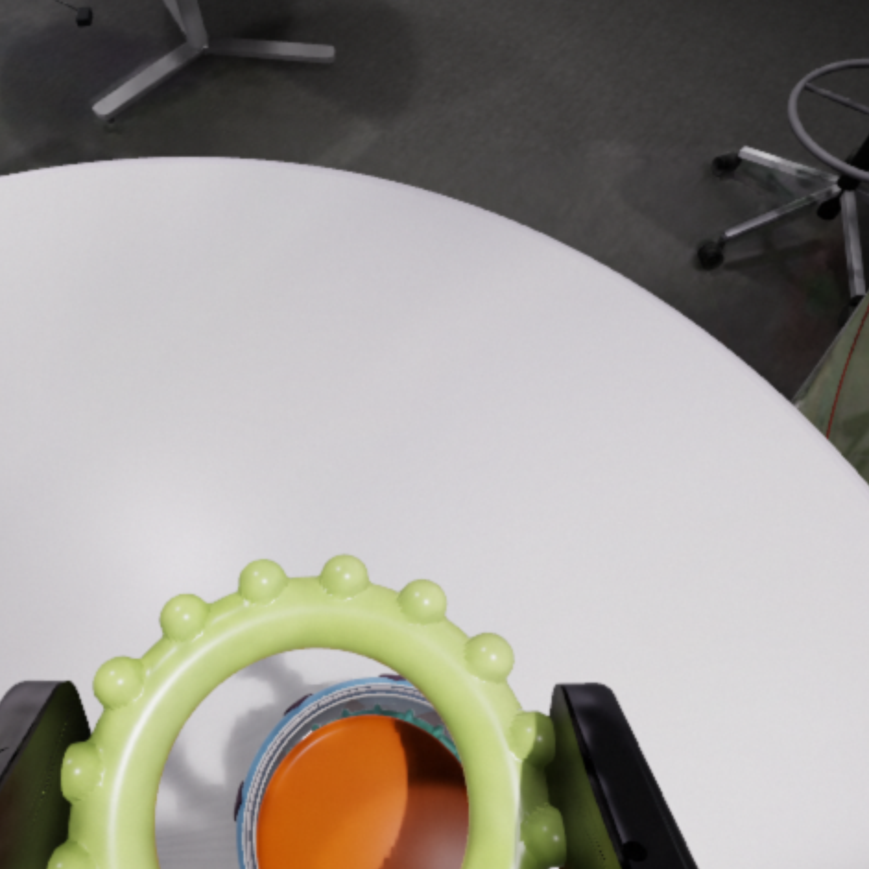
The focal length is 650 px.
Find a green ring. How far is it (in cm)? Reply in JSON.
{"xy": [499, 753], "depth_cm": 8.4}
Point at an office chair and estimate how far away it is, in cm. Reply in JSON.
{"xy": [849, 172], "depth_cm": 147.4}
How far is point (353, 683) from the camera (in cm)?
23.2
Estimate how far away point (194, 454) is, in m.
0.37
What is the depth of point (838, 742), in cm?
29.3
